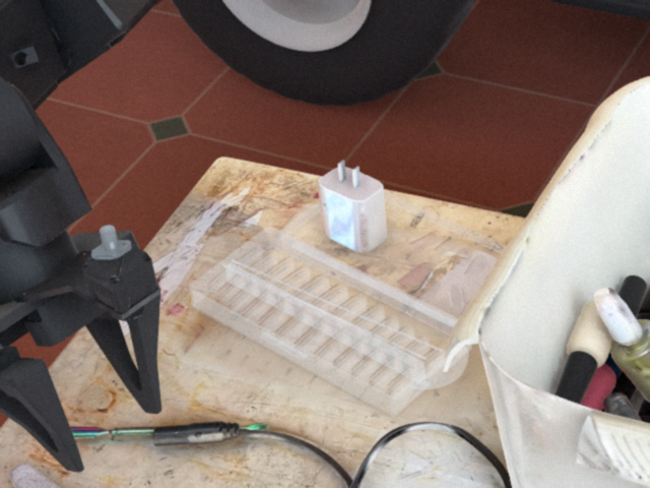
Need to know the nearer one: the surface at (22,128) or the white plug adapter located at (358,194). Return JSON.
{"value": "surface at (22,128)"}
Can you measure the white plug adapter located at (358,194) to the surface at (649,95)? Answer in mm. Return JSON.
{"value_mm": 200}
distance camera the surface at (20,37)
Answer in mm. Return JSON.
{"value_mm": 959}
